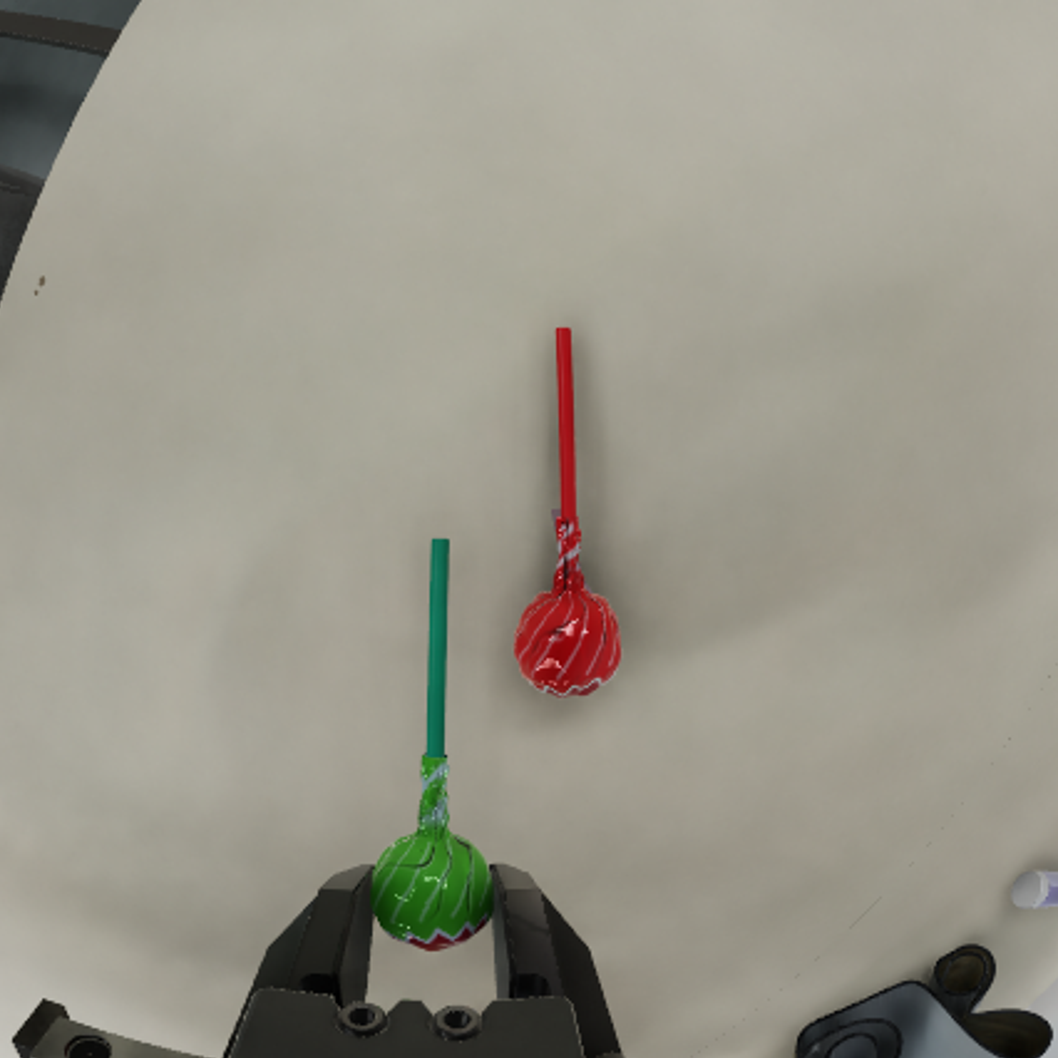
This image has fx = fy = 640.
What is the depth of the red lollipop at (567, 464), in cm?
15.1
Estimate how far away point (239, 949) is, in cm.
20.2
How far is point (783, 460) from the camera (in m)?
0.156
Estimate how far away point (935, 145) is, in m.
0.135
